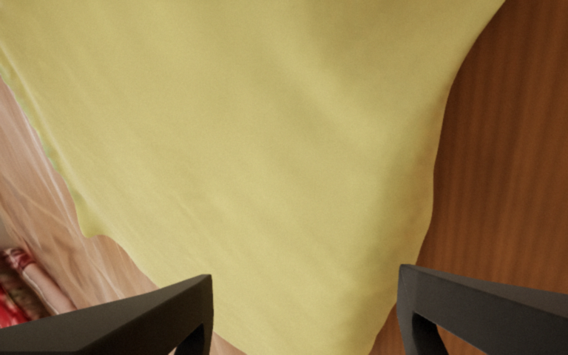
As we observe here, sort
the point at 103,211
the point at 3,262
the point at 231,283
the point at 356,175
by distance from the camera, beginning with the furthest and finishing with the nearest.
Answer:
the point at 3,262
the point at 103,211
the point at 231,283
the point at 356,175

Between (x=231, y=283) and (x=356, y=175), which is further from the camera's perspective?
(x=231, y=283)

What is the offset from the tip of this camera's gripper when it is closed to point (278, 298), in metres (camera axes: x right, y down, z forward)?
(-0.008, 0.014, 0.050)

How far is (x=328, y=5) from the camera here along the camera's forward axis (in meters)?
0.085

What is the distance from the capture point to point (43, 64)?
0.645ft

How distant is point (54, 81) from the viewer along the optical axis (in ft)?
0.660

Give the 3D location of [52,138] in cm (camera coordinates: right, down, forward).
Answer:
(-13.0, -2.2, 26.9)

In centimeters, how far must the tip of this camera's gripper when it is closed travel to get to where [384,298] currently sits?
3.2

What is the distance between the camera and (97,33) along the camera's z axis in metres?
0.145

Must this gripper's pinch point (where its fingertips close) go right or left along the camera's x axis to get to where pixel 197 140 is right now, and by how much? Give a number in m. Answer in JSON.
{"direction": "left", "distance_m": 0.032}

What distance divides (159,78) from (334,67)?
0.211 feet

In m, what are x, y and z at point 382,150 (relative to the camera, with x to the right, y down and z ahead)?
(0.019, -0.005, 0.094)

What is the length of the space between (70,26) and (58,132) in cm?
10.5

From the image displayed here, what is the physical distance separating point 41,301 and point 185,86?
1.432 meters

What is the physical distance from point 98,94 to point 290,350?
130 millimetres

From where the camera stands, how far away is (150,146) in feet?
0.559

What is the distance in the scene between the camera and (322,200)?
0.117 m

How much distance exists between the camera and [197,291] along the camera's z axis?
0.345ft

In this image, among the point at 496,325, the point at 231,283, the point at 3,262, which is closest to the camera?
the point at 496,325

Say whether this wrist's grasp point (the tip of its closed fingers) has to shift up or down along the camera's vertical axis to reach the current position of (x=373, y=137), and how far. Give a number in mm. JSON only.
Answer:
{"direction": "up", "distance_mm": 38}

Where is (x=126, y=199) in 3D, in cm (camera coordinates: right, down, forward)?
(-7.8, 1.1, 23.8)

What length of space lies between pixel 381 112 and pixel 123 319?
0.057 metres

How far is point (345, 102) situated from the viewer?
93 mm

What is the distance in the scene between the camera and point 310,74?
0.307 ft

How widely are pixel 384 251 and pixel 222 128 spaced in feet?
0.174

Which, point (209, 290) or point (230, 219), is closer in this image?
point (209, 290)

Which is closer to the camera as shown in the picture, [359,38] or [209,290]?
[359,38]
